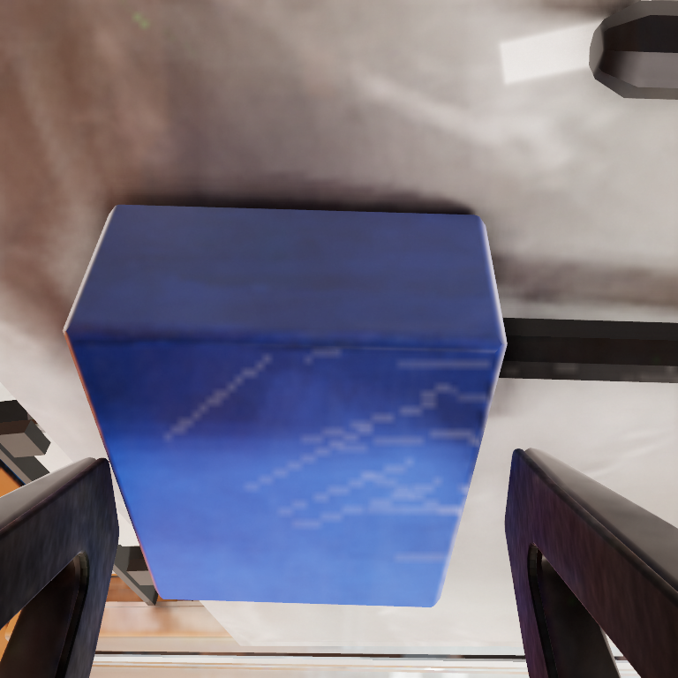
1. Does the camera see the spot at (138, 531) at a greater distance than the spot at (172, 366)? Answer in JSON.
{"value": true}
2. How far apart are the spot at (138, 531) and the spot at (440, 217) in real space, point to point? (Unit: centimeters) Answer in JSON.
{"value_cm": 5.7}
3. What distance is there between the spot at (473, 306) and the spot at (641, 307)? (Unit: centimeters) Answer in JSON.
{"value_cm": 3.2}
